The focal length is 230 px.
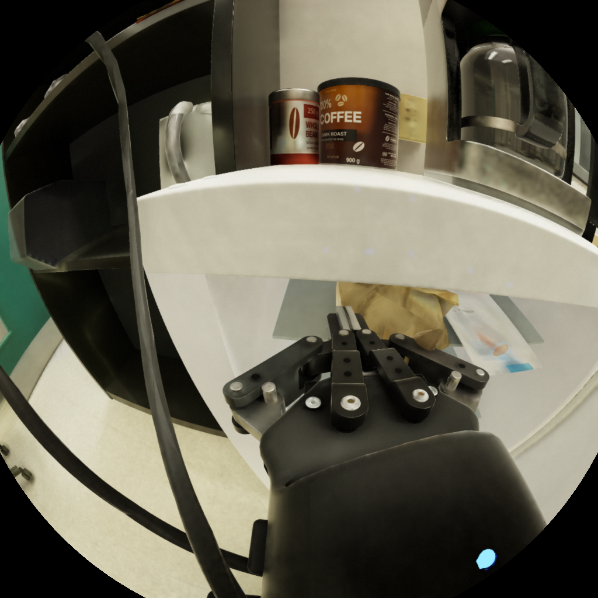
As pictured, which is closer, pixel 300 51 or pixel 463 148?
pixel 463 148

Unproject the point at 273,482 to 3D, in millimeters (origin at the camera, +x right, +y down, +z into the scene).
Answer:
(-7, 52, 51)

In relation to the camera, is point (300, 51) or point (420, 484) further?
point (300, 51)

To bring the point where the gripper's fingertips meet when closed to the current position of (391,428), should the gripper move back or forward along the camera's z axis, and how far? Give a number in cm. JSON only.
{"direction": "back", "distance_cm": 10.3}

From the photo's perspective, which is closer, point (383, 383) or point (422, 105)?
point (383, 383)

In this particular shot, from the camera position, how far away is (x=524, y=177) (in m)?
0.118

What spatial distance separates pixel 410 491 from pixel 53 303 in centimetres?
106.8

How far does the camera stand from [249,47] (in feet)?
0.617

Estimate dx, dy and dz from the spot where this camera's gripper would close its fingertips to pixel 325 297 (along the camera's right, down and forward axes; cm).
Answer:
(0.3, -1.6, 13.6)

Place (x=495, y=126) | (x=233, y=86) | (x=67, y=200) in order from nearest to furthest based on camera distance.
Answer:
(x=495, y=126) < (x=233, y=86) < (x=67, y=200)

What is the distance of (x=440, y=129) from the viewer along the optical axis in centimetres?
18.4

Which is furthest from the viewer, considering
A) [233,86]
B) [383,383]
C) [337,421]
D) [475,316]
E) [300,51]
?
[300,51]

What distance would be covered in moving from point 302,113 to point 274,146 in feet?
0.255

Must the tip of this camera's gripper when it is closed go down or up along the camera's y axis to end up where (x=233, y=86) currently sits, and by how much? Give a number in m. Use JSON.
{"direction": "up", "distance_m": 0.270}

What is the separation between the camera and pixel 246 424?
0.080 metres

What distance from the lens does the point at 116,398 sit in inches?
31.14

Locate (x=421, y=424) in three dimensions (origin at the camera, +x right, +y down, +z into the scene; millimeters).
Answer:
(43, 44, 65)

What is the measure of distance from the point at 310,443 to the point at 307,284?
0.910ft

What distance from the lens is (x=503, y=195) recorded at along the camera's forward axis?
13.8 centimetres

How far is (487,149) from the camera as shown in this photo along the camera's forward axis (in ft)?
0.403

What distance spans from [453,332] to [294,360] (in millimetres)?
235

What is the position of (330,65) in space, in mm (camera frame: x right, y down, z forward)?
(75, -547, 342)

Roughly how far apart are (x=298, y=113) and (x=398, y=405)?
41.0cm

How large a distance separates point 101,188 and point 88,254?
0.298 meters

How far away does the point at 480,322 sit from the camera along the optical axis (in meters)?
0.244

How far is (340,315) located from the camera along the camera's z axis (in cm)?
14.9

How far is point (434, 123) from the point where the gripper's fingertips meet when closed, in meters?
0.286
